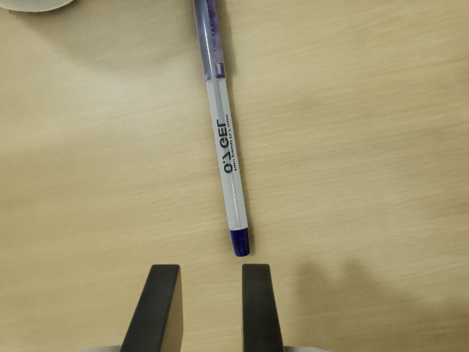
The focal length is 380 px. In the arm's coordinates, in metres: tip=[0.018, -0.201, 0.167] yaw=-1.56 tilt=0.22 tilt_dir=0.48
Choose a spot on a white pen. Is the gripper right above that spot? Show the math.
White pen: at (226, 128)
Going straight down, the gripper lands at: (241, 222)
Error right in the picture ≈ -0.007 m
Error up in the picture ≈ 0.047 m
Picture right, in the arm's axes = (cos(yaw), sin(yaw)) = (cos(-1.56), sin(-1.56)) = (0.011, -1.000)
Picture up, in the arm's axes = (-sin(yaw), cos(yaw)) = (1.000, 0.011)
Move = error right × picture right + error up × picture up = -0.007 × (0.011, -1.000) + 0.047 × (1.000, 0.011) = (0.047, 0.008) m
Goal = tip + move = (0.018, -0.201) + (0.047, 0.008) = (0.065, -0.193) m
Distance to move = √(0.047² + 0.008²) = 0.048 m
Lined up (within 0.02 m)? 0.048 ≥ 0.02, so no
